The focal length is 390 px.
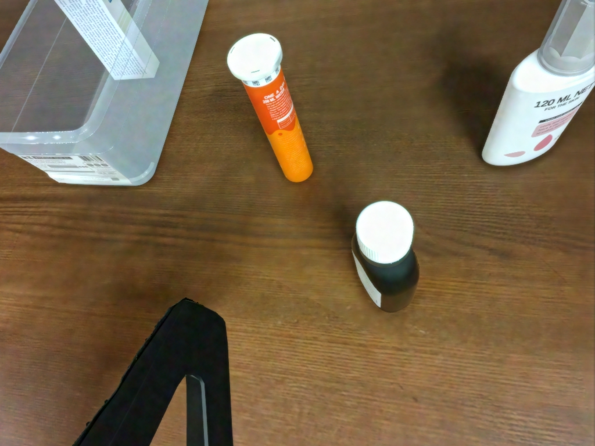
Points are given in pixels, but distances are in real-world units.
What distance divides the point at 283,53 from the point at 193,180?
17.2 centimetres

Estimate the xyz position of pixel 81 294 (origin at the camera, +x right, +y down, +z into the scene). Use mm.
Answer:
(-197, 65, 359)

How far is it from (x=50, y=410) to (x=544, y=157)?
453 millimetres

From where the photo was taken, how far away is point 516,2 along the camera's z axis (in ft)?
1.279

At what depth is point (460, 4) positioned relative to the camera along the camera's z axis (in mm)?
403

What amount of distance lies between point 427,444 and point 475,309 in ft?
0.321

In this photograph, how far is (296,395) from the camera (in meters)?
0.288

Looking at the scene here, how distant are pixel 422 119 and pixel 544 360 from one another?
0.707 ft

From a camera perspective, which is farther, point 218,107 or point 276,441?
point 218,107

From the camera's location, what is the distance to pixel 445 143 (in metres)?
0.344

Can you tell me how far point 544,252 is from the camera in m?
0.292

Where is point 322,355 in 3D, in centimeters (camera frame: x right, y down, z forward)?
(1.9, 10.0, 29.5)

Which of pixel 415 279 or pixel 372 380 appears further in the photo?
pixel 372 380

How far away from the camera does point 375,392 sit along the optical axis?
0.912 ft

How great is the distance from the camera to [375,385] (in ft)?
0.919

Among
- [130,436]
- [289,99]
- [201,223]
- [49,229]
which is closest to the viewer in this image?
[130,436]

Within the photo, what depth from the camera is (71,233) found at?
1.275 ft
